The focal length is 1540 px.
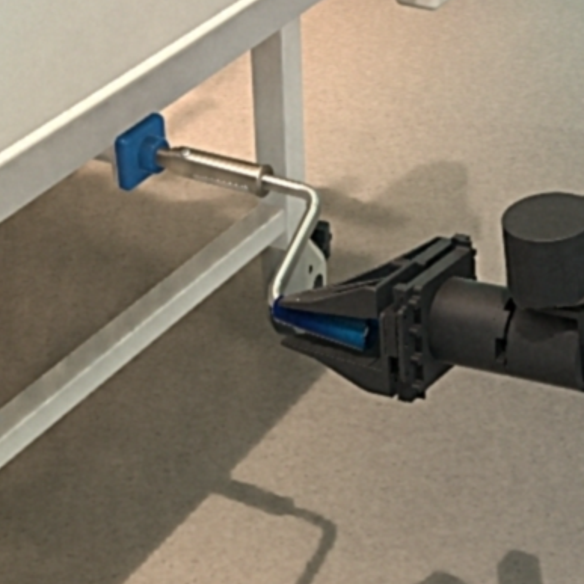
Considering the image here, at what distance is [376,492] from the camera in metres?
1.46

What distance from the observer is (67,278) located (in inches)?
71.44

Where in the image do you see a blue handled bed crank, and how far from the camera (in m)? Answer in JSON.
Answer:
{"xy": [367, 332], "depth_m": 1.020}

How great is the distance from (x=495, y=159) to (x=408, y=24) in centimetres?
46.9

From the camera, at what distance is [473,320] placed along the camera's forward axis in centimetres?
97.1

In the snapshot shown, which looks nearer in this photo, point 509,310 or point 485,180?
point 509,310

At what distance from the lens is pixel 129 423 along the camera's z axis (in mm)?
1570

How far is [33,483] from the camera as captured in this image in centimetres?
149.2

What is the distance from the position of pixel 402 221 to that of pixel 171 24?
88.3 centimetres

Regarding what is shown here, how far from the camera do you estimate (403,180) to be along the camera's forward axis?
6.548 feet

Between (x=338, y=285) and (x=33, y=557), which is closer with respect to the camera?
(x=338, y=285)

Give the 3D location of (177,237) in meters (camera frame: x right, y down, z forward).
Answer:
(-0.140, -0.066, 1.888)

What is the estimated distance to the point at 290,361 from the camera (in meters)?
1.66

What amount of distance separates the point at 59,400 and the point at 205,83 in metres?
1.03

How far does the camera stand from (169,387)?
5.321ft

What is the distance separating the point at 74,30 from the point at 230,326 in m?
0.78

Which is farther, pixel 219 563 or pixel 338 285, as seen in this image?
pixel 219 563

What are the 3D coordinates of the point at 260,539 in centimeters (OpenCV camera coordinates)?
(-2.9, 22.8, 141.2)
